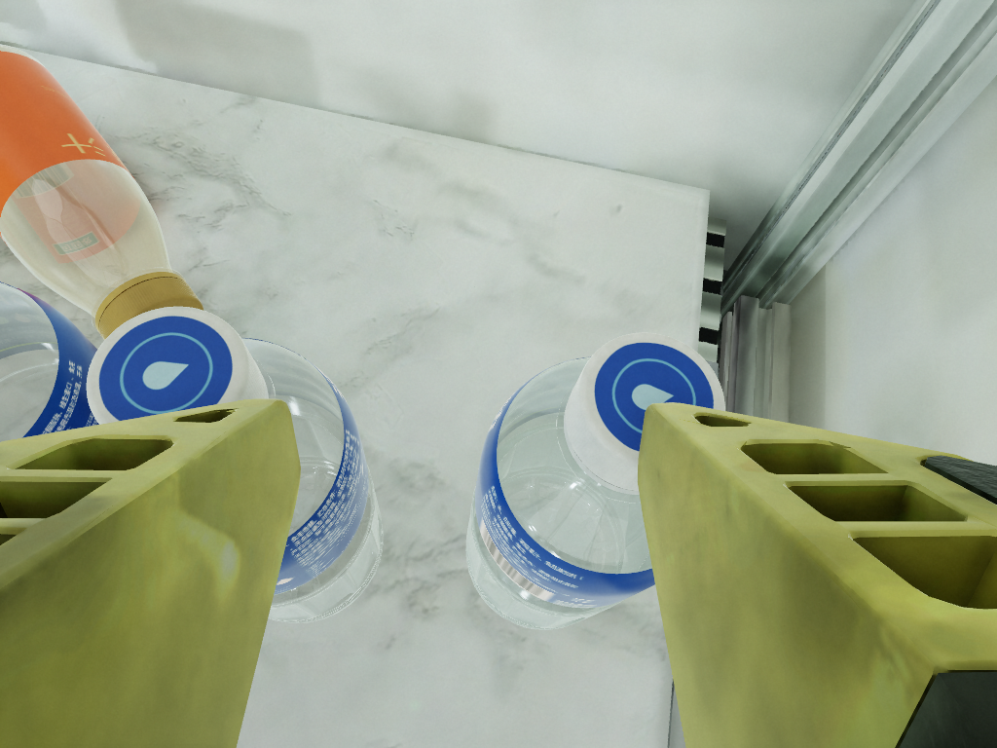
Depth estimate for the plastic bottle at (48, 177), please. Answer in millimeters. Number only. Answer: 290
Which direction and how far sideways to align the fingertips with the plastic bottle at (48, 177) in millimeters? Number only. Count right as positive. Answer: -174
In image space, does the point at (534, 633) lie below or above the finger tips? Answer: below
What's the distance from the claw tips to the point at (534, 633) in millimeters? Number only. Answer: 213
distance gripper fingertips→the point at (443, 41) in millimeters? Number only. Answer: 288
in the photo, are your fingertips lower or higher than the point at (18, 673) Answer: higher
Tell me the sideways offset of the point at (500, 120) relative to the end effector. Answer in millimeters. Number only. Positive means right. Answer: 7
